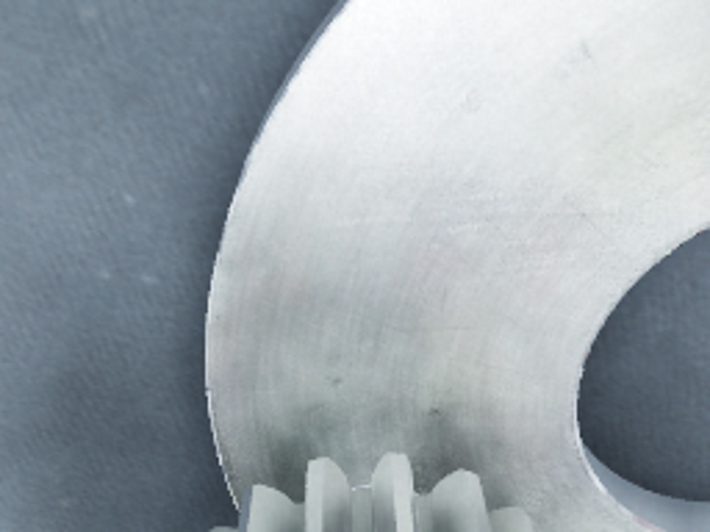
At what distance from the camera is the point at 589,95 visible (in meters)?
0.073

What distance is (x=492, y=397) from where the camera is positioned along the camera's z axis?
0.091m

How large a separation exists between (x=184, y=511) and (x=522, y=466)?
48mm

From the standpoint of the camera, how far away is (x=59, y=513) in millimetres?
109

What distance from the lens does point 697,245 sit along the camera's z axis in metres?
0.091

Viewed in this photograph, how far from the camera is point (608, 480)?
4.06 inches

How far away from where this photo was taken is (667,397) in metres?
0.102

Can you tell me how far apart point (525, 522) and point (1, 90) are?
0.074 m

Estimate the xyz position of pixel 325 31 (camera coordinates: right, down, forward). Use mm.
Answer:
(-3, -22, 70)

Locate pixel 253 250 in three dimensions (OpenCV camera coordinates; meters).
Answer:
(-0.011, -0.002, 0.081)

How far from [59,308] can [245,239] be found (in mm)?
29

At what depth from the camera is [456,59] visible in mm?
71

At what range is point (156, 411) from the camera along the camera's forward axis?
0.101m

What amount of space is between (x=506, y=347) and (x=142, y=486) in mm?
55

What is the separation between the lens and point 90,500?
10.8 centimetres

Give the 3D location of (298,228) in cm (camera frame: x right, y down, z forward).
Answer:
(-0.6, -0.4, 7.9)
